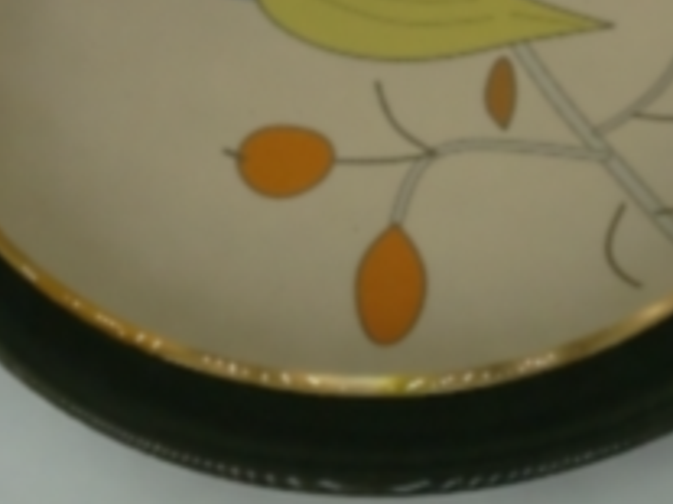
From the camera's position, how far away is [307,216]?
166 millimetres

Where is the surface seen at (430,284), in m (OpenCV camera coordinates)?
(0.018, 0.006, 0.153)

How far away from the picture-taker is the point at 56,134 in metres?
0.179

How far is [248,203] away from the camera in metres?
0.169

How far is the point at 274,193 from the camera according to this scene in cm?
16.9

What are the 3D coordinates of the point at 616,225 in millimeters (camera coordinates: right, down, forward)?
(53, -5, 148)

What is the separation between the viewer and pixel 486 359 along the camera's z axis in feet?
0.433

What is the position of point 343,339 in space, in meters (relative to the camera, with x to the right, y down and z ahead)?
(0.002, 0.016, 0.147)

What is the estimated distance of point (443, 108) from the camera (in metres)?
0.171

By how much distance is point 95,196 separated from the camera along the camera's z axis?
0.562 feet

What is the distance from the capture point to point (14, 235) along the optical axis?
0.156 meters

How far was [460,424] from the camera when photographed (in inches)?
5.55
